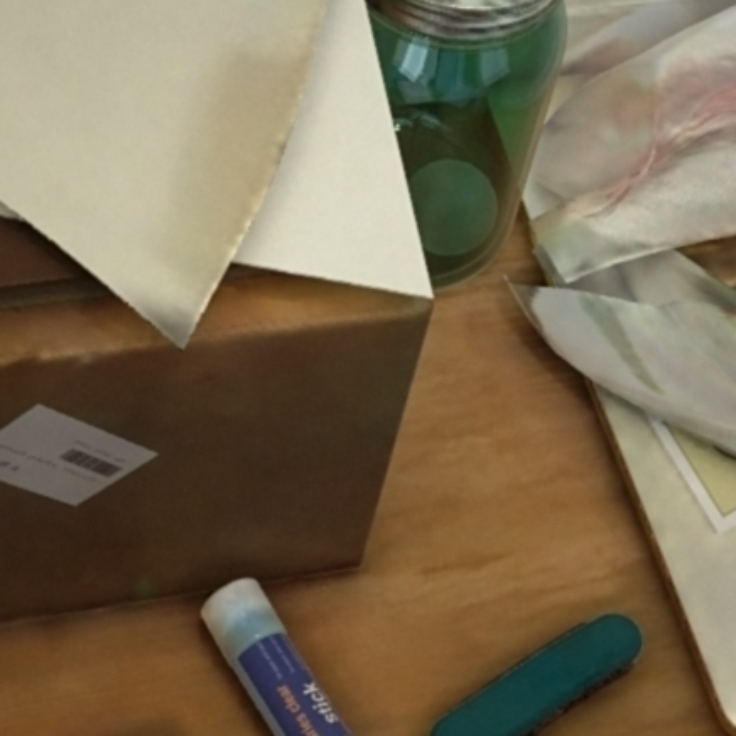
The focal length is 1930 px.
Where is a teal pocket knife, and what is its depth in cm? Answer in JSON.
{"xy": [554, 684], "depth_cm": 68.2}
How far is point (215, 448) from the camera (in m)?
0.620
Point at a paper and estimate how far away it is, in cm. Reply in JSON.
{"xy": [56, 88], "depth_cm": 59.6}
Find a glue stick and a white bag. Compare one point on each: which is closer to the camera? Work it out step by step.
Glue stick: pixel (270, 667), depth: about 66.5 cm
White bag: pixel (699, 117), depth: about 78.9 cm
Depths: 66.5 < 78.9
Closer to the camera: glue stick
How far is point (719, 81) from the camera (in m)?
0.800
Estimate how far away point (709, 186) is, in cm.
78.1
